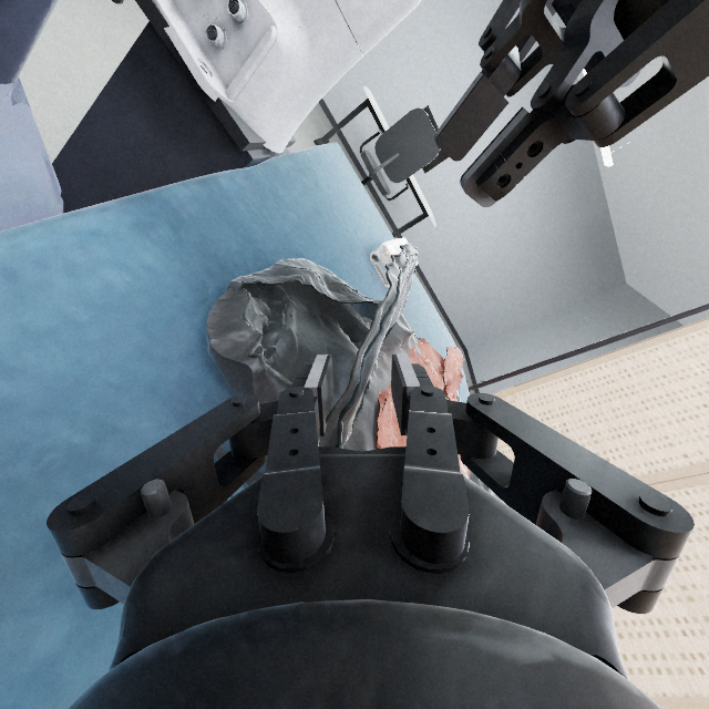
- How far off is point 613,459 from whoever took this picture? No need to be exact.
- It's about 104 centimetres away.
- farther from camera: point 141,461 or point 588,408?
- Point 588,408, by depth.
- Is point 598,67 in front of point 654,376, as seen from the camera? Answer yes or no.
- Yes.
